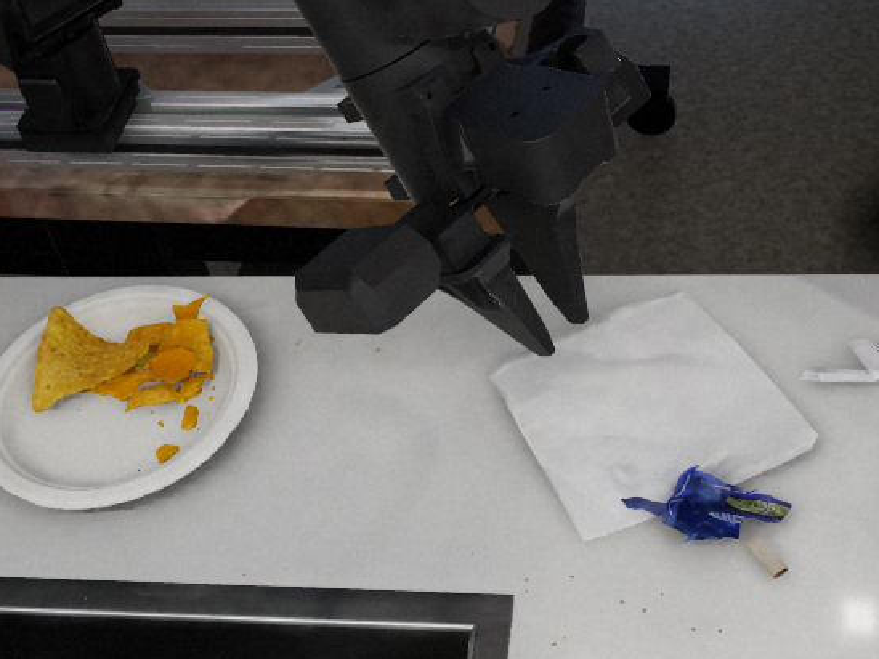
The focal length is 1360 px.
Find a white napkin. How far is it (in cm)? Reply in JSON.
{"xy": [610, 441], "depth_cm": 66.0}
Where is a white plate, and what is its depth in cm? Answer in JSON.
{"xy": [117, 470], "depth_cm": 68.6}
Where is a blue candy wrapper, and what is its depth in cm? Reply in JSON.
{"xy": [698, 509], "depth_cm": 61.4}
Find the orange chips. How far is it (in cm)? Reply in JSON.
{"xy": [95, 358], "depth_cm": 73.4}
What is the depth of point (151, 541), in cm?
65.5
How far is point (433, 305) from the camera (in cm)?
74.4
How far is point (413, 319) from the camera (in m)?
0.738
